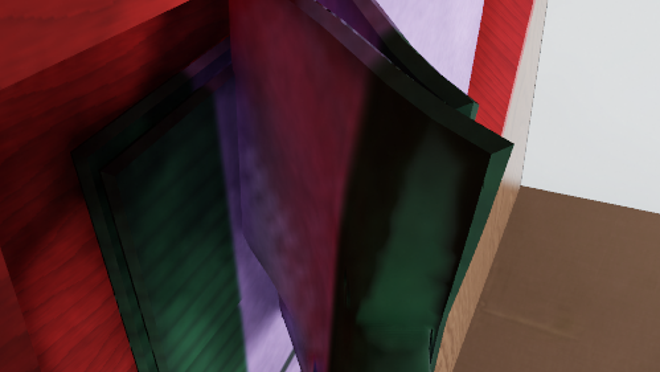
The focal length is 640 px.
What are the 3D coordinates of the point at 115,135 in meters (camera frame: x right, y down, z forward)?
(-0.039, -0.009, 0.114)

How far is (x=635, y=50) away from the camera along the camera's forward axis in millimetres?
697

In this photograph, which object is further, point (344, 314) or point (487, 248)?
point (487, 248)

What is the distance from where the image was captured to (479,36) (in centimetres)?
33.6

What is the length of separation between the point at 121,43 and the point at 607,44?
683 millimetres

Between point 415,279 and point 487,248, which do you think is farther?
point 487,248

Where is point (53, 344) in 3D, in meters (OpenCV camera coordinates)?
(-0.054, 0.031, 0.120)

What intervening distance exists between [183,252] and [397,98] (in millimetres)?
75

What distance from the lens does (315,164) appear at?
10.9cm

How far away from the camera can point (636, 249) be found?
37.72 inches

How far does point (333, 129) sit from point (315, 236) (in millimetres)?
25

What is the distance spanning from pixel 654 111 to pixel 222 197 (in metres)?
0.742

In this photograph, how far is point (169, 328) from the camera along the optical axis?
0.143 metres

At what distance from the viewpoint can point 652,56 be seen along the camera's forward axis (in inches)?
27.35

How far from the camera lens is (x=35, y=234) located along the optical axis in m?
0.108

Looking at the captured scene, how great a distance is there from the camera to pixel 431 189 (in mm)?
78
